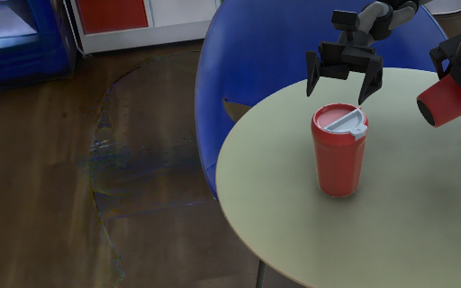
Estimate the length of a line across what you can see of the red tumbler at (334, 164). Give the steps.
Physical size ≈ 7.3 cm
Opposite edges: (315, 164), (361, 165)
Size in the image = sqrt((361 - 315)^2 + (165 - 164)^2) = 46 px
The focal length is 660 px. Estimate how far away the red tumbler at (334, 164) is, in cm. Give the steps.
Depth = focal length * physical size / size in the image = 660 * 7.3 / 46 = 104.7 cm
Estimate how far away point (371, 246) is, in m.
0.994
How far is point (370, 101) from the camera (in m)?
1.275
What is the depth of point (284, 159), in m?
1.164
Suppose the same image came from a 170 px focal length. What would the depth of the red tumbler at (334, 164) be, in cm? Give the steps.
Depth = focal length * physical size / size in the image = 170 * 7.3 / 46 = 27.0 cm
